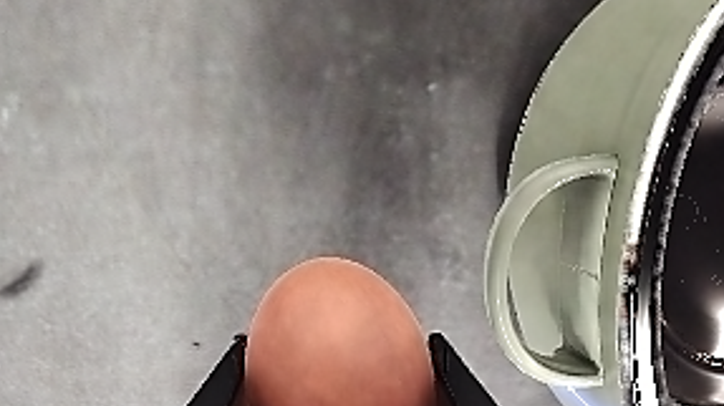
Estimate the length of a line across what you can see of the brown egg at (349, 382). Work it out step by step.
Real size ≈ 4.0 cm
Endpoints: (244, 382), (433, 382)
Apparent size = 433 - 244 = 189 px
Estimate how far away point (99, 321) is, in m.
0.304
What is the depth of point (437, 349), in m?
0.142
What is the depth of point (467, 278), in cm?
29.8
